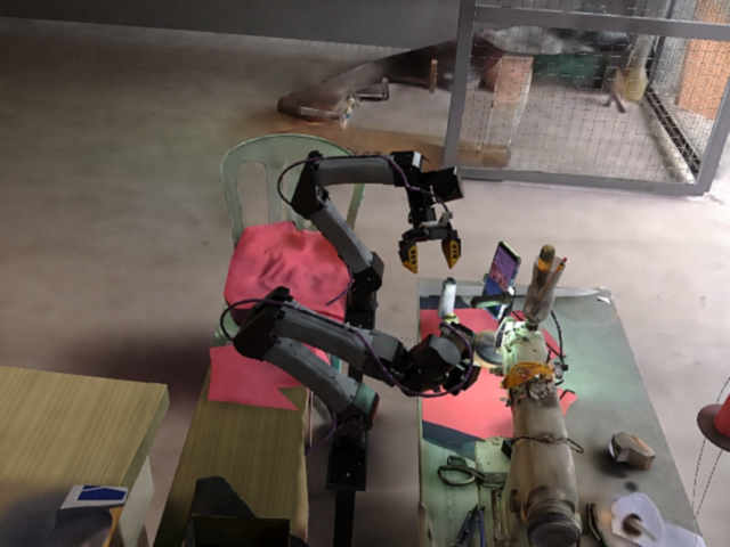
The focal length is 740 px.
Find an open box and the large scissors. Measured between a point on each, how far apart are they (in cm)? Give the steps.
Open box: pixel (246, 538), depth ~ 157.8 cm
Large scissors: pixel (491, 482), depth ~ 148.5 cm
Offset across the image ~ 52.5 cm
Depth offset = 157.8 - 148.5 = 9.3 cm
Straight-line distance = sqrt(offset across the image**2 + depth offset**2) = sqrt(52.5**2 + 9.3**2) = 53.3 cm
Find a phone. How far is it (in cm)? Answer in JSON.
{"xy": [502, 269], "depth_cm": 166.4}
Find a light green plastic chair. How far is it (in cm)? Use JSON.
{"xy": [297, 150], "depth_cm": 246.5}
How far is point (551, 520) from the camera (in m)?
1.19
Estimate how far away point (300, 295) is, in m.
2.34
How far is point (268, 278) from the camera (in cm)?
241.0
